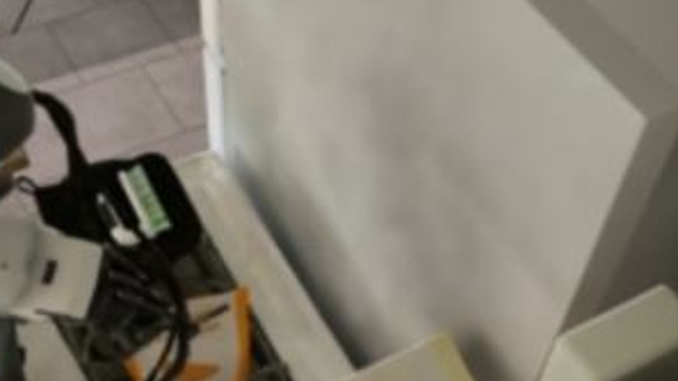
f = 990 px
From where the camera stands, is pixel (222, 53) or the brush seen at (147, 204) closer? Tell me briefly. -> That's the brush seen at (147, 204).
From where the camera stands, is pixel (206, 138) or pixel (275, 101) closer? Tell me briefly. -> That's pixel (275, 101).
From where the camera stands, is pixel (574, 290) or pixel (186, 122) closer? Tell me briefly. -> That's pixel (574, 290).
